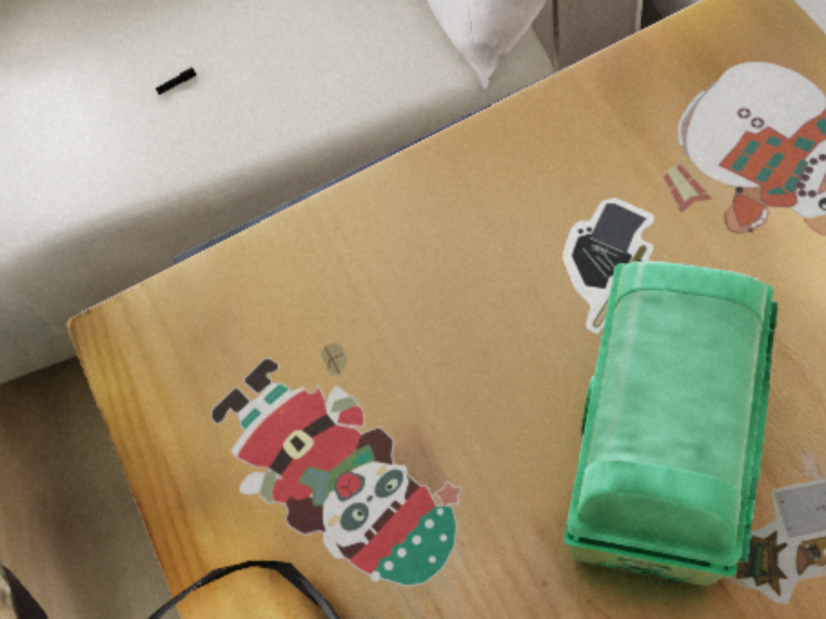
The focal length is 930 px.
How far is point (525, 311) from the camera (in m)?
0.532
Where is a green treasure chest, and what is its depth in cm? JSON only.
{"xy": [699, 461], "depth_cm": 38.6}
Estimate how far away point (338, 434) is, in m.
0.518
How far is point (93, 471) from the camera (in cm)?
158.1
